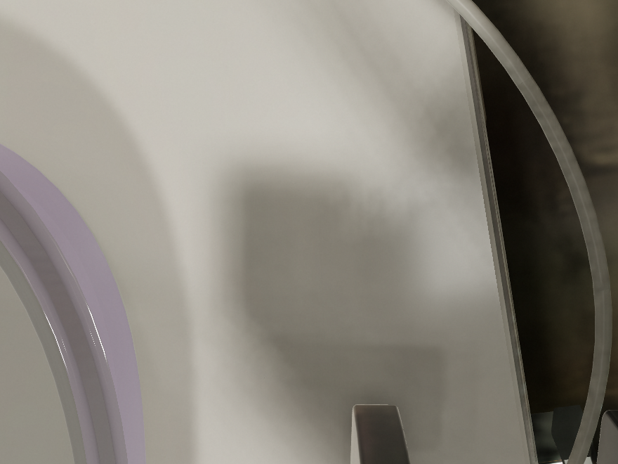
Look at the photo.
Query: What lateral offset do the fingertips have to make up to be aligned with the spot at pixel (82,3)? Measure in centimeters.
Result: Left 7.2 centimeters
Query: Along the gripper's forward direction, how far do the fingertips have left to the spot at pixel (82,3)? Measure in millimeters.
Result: 45 millimeters
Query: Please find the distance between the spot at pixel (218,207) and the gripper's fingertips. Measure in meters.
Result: 0.071 meters
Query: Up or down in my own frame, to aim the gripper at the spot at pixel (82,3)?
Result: Up
